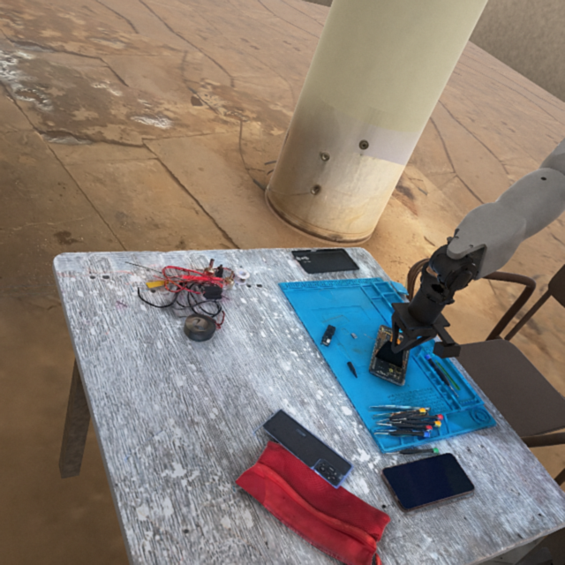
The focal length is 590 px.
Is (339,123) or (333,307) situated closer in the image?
(333,307)

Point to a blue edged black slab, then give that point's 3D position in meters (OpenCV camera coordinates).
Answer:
(315, 455), at (0.056, 0.294, 0.996)

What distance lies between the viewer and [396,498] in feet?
3.208

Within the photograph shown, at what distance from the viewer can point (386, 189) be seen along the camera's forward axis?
2797 millimetres

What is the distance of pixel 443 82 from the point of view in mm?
2528

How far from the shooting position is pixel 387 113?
8.169ft

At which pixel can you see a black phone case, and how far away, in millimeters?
(320, 259), 1479 millimeters

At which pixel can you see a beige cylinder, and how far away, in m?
[338,134], 2.575 m

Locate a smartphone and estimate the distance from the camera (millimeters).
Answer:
(433, 482), 1029 millimeters

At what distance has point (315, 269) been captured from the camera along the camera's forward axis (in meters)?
1.439

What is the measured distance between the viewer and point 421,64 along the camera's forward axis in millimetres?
2376

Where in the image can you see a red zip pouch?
(290, 479)

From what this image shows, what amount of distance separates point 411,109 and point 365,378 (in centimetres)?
166.1

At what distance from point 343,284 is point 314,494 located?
0.591 m

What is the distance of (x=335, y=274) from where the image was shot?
144.9 centimetres

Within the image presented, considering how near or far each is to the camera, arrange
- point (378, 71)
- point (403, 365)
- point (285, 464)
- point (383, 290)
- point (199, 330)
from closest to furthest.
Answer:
point (285, 464), point (199, 330), point (403, 365), point (383, 290), point (378, 71)

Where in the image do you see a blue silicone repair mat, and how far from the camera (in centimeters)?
(345, 296), 138.8 centimeters

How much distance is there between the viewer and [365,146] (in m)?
2.571

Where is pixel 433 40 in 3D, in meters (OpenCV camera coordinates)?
(0.593, -0.955, 2.318)

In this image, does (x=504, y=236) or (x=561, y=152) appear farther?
(x=561, y=152)

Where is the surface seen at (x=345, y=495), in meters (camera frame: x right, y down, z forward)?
(0.102, 0.346, 0.953)

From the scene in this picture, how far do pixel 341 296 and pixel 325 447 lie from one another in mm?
444

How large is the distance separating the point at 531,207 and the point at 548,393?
0.884m
